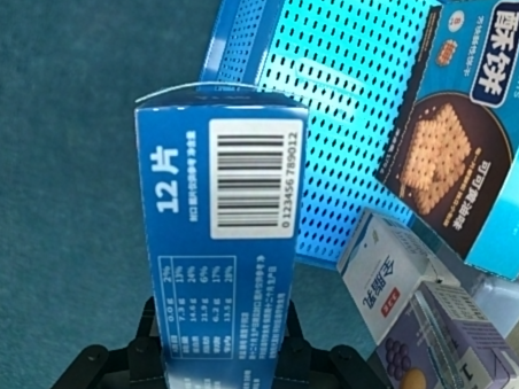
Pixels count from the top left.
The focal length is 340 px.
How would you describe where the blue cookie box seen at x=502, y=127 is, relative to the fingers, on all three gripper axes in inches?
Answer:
Looks like 5.8 inches right, 3.8 inches up and 0.4 inches forward.
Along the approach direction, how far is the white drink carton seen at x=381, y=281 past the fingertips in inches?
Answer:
It's 2.2 inches.
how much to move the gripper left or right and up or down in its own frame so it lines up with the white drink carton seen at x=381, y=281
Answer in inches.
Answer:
In the tool frame, pointing the fingers straight at the white drink carton seen at x=381, y=281 calls for a shift of 4.6 inches right and 1.1 inches down.
